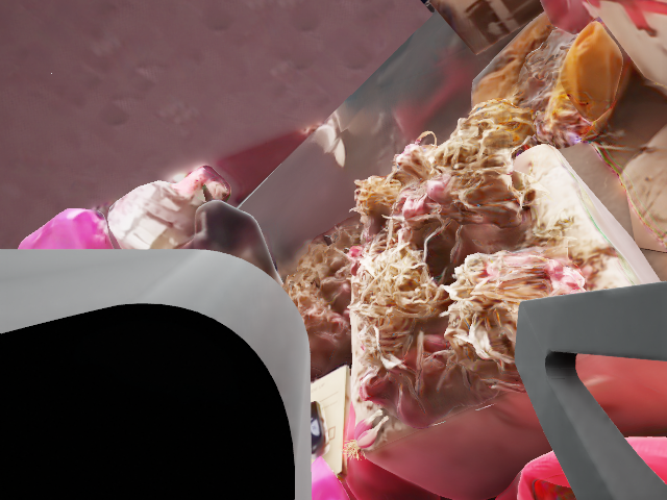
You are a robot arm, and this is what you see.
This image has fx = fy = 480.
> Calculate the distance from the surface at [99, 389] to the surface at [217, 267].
The distance is about 1.1 cm.
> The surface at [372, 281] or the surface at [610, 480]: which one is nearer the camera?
the surface at [610, 480]
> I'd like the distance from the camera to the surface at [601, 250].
I'd estimate 57.4 cm.
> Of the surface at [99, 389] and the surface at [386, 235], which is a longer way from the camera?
The surface at [386, 235] is farther.
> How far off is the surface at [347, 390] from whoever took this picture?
About 102.1 cm from the camera.
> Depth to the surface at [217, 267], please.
Looks like 2.3 cm.
